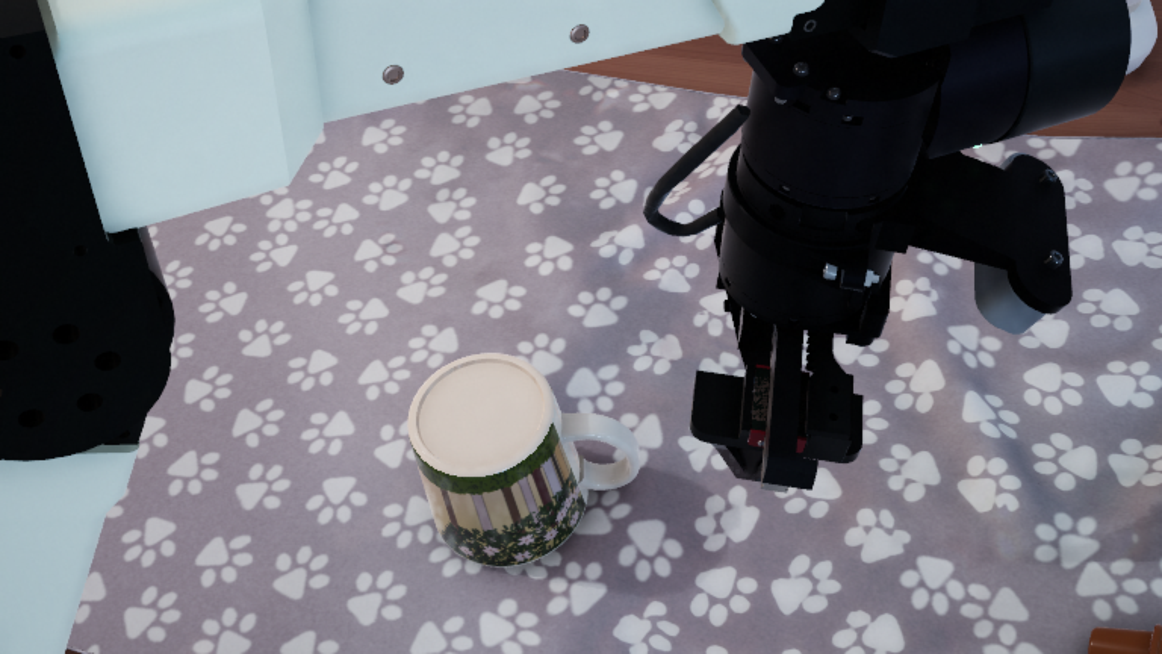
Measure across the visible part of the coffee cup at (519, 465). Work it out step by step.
Physical size ≈ 10.5 cm
Endpoints: (435, 372), (575, 528)
Apparent size = √((575 - 435)² + (528 - 372)²) = 210 px
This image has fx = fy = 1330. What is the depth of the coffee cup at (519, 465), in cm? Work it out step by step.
Distance from the camera = focal length × physical size / apparent size = 1330 × 10.5 / 210 = 66.5 cm
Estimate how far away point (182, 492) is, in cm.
72.5
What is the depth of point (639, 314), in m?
0.763
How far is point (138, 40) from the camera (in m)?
0.267
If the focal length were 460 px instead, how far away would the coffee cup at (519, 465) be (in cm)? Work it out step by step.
Distance from the camera = focal length × physical size / apparent size = 460 × 10.5 / 210 = 23.0 cm
